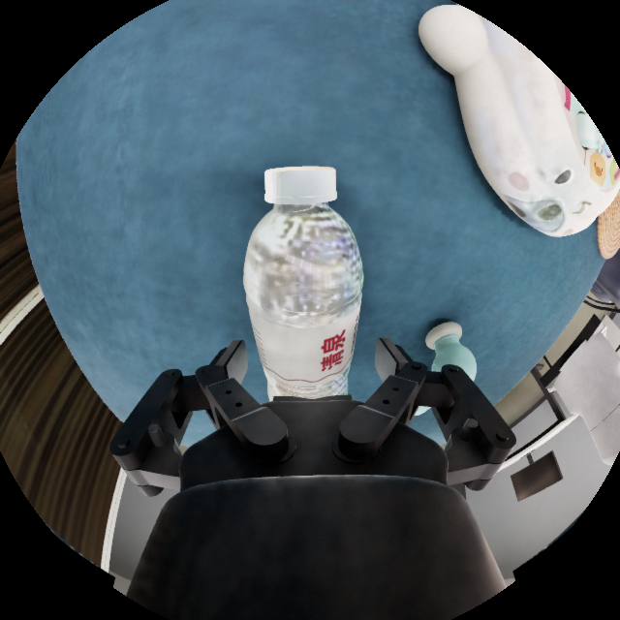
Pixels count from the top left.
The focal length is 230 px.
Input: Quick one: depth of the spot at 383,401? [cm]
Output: 7.4 centimetres
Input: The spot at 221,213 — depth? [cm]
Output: 12.5 centimetres
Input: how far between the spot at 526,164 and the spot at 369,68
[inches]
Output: 3.9 inches
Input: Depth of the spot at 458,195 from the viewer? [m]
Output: 0.116 metres
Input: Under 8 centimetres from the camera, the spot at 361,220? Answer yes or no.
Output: No
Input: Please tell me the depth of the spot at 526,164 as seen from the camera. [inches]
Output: 2.8 inches
